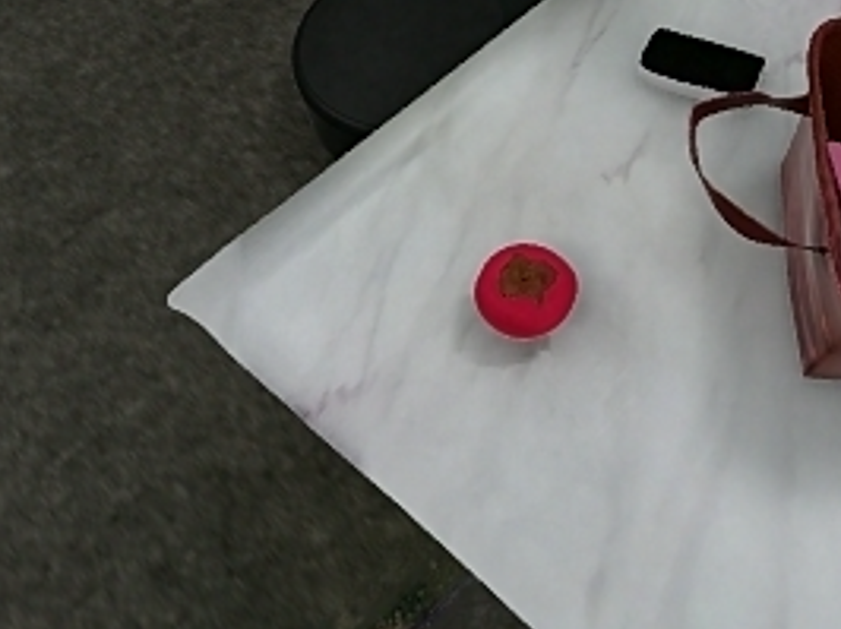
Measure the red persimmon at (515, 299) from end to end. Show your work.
Physical size ≈ 7.9 cm
Edge pixels: (490, 325), (559, 256)
Size in pixels = √((559 - 490)² + (325 - 256)²) = 98 px
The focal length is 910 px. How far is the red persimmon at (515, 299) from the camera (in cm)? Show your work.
Distance = focal length · physical size / size in pixels = 910 · 7.9 / 98 = 73.4 cm
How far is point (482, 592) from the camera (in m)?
1.35
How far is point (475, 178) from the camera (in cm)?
85.2
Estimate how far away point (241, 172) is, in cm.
177.9
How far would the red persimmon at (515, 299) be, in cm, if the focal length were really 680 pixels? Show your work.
Distance = focal length · physical size / size in pixels = 680 · 7.9 / 98 = 54.8 cm
